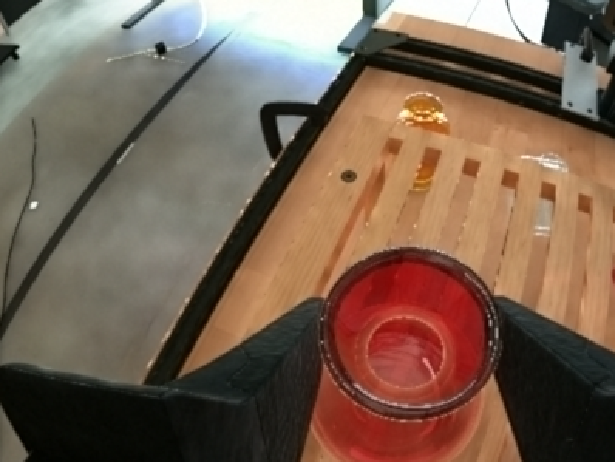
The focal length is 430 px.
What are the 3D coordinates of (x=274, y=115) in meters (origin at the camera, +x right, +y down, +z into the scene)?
(-0.041, -0.138, 0.496)

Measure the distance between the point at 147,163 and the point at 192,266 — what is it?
1.812 ft

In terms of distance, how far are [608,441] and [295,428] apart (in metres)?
0.058

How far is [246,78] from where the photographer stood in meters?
1.822

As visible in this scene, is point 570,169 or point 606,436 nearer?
point 606,436

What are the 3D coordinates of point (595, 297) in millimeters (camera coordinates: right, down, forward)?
(155, 36, 191)

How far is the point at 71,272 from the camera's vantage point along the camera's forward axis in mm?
1381

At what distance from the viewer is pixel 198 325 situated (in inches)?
15.08

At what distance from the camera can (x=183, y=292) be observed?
4.196ft

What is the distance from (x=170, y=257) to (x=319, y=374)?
1340 millimetres

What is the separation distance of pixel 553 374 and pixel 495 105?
1.724 feet

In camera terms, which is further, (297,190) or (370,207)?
(297,190)

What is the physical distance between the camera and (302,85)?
1.738m

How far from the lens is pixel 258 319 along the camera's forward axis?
21.4 centimetres

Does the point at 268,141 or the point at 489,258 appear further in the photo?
the point at 268,141

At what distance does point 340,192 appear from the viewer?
251 mm

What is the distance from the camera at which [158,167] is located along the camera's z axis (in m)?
1.589
